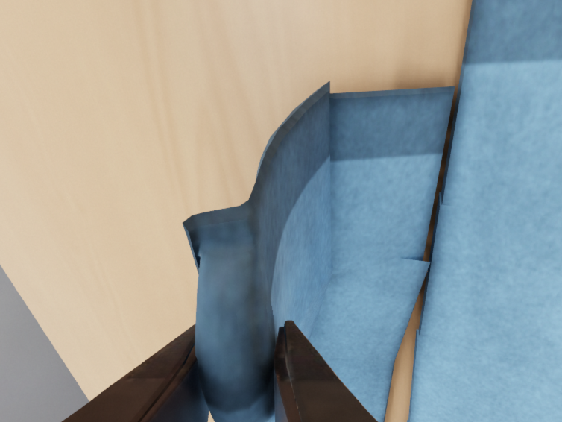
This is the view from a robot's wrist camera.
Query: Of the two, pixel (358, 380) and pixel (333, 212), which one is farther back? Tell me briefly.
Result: Probably pixel (358, 380).
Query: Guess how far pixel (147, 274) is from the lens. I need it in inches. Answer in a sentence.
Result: The camera is 12.0 inches from pixel (147, 274).
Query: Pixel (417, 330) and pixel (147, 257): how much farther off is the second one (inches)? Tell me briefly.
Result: About 3.7 inches further away.
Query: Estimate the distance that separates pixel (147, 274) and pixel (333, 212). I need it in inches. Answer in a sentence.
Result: It comes to 8.3 inches.
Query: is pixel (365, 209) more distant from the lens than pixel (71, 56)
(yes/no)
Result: no
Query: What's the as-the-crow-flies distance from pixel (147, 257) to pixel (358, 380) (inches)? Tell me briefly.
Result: Estimated: 7.0 inches.
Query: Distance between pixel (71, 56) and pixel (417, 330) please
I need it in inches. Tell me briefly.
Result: Approximately 9.6 inches.
